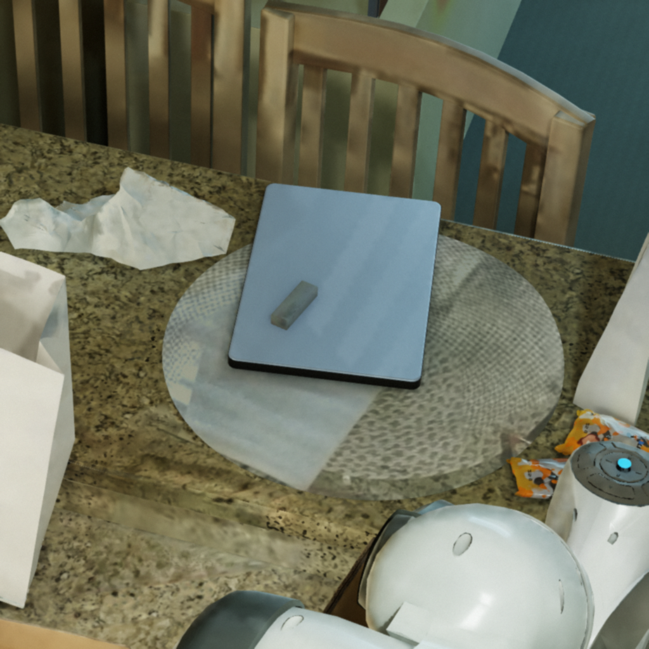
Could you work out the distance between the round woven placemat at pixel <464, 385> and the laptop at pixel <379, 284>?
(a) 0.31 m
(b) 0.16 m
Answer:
(b)
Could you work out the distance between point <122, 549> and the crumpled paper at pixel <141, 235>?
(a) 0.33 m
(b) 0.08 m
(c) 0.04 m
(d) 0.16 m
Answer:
(a)
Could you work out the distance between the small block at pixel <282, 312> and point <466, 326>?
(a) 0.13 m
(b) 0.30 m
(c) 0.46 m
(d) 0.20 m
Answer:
(d)
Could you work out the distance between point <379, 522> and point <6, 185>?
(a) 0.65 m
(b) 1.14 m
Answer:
(a)
